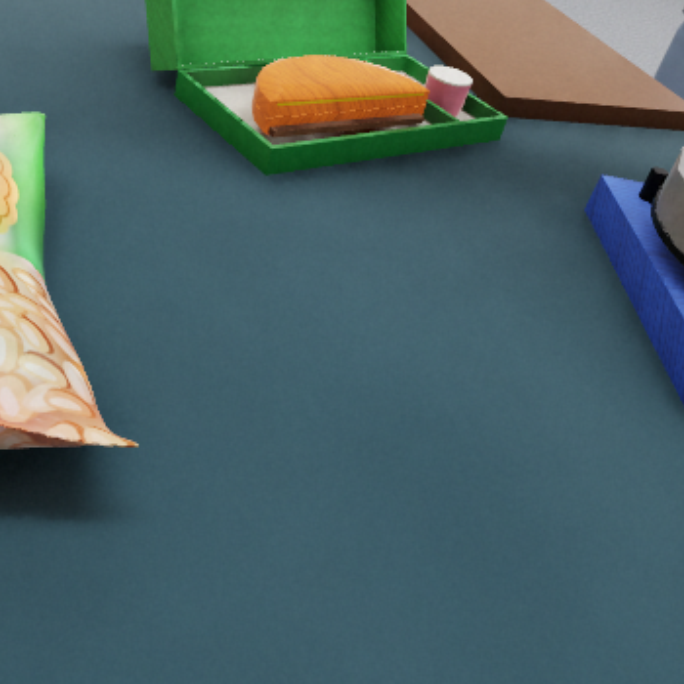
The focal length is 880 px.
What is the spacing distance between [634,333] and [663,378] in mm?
30

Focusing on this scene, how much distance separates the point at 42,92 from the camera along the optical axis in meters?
0.447

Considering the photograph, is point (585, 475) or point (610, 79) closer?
point (585, 475)

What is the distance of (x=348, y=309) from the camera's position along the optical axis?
36.1 centimetres

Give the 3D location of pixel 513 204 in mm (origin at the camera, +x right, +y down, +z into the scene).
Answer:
(89, -73, 475)

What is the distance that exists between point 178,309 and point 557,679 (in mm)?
180

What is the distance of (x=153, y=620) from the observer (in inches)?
8.97

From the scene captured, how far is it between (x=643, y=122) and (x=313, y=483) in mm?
438

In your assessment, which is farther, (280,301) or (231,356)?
(280,301)

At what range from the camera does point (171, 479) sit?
26.6cm

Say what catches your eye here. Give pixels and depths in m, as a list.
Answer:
- board [493, 34]: 0.662 m

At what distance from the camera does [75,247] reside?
347 millimetres

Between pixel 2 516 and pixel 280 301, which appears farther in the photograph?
pixel 280 301

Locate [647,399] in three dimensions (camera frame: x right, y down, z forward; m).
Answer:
(0.120, 0.023, 0.364)

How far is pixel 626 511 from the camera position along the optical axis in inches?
12.15

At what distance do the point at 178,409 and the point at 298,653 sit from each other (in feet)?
0.306

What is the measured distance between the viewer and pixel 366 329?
0.353 meters

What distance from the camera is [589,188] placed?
0.515 metres
